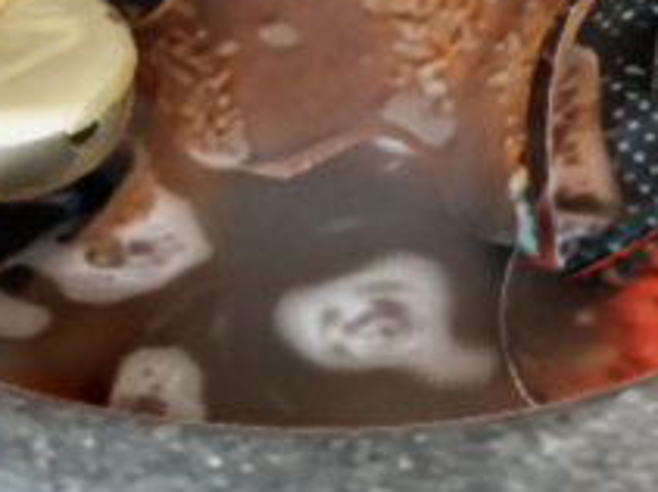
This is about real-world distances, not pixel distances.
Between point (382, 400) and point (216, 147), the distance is 0.1 metres.
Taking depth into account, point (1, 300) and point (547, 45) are 0.2 metres apart.
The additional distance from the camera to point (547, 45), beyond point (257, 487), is 0.2 metres.
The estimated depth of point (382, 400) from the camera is 1.6 metres.
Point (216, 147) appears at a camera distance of 1.7 metres.
